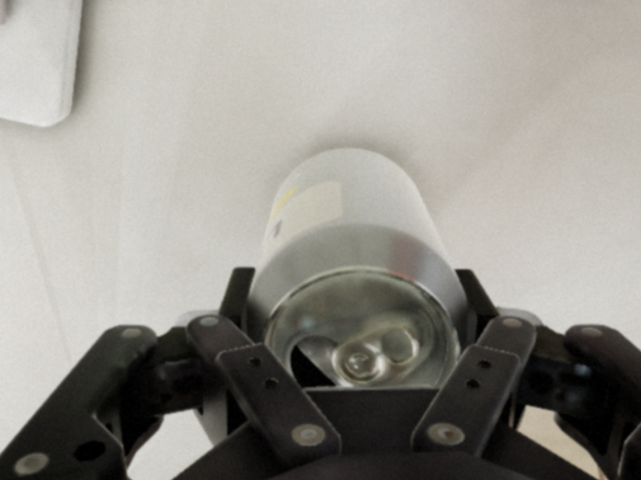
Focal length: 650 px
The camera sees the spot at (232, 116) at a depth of 28.6cm.
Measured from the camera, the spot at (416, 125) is 28.8cm away.
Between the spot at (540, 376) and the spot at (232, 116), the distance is 17.8cm.
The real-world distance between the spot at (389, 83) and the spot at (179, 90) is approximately 9.1cm.
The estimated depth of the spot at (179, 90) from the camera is 28.2cm.
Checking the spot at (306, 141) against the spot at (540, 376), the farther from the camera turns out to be the spot at (306, 141).
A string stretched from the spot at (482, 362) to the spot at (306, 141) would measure 17.0cm.
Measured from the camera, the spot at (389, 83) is 28.1cm away.
